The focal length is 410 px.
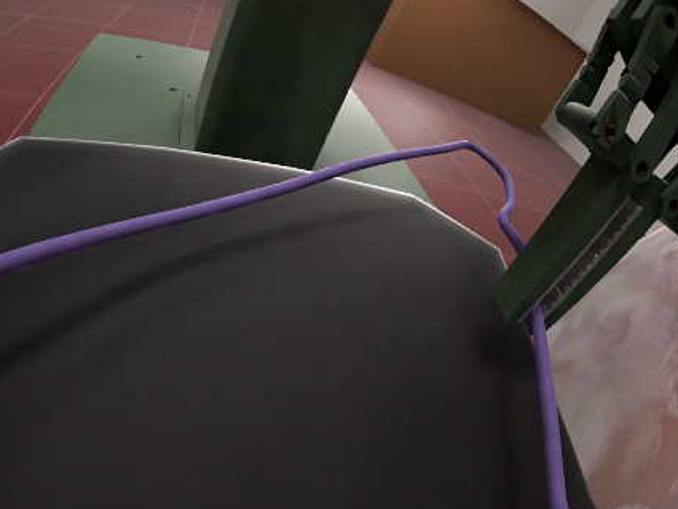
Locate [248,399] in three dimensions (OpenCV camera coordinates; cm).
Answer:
(-2.8, 4.4, 11.6)

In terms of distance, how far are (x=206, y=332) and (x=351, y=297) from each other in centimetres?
6.4

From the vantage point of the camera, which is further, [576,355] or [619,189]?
[576,355]

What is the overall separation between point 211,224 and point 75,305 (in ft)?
0.226

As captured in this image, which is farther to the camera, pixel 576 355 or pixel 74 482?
pixel 576 355

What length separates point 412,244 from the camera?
21.7 cm

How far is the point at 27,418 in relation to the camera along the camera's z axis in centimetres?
8.2

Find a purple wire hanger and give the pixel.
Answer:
[66,243]

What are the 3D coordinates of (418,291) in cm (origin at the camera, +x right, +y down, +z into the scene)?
(3.7, 1.7, 18.9)

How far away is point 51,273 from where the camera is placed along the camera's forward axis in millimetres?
116

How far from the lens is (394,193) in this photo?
0.845 feet

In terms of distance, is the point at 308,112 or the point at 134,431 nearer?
the point at 134,431

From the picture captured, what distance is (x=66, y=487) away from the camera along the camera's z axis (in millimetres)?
75

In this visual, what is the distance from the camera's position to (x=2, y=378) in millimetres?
85

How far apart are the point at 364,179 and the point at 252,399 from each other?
0.463 meters

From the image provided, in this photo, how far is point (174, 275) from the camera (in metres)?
0.139

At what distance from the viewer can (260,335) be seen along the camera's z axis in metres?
0.136

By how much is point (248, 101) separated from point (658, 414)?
1.460ft
